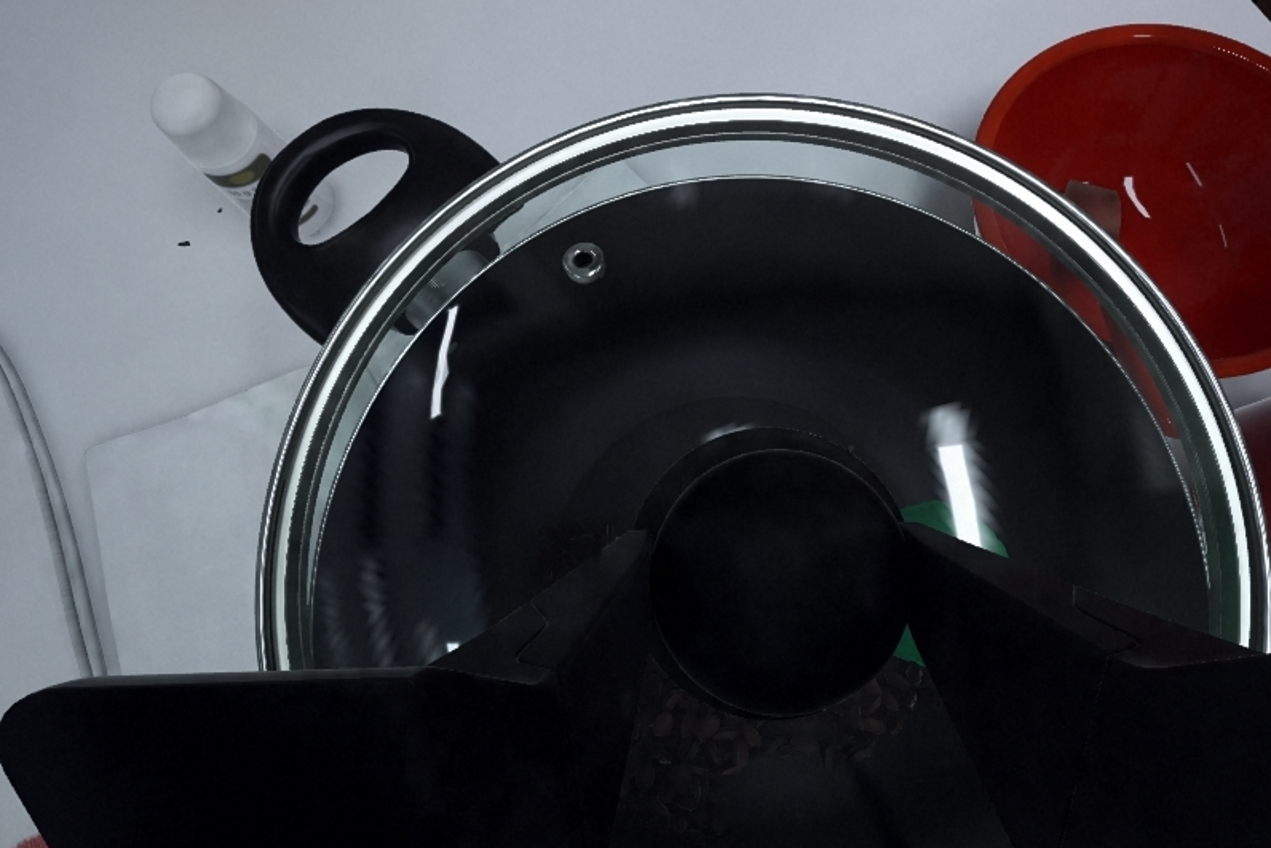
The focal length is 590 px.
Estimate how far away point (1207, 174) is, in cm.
27.5
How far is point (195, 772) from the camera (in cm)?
3.9
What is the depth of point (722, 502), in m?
0.098
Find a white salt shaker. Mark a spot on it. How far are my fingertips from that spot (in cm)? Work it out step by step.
Where the fingertips would meet: pixel (761, 555), depth ≈ 11.1 cm
White salt shaker: pixel (187, 96), depth ≈ 24.0 cm
Ahead = object depth - fingertip depth = 24.0 - 11.1 = 12.9 cm
Right of the fingertips ≈ -22.1 cm
Down from the fingertips ≈ -16.7 cm
Distance = sqrt(ahead^2 + right^2 + down^2) = sqrt(12.9^2 + (-22.1)^2 + (-16.7)^2) = 30.6 cm
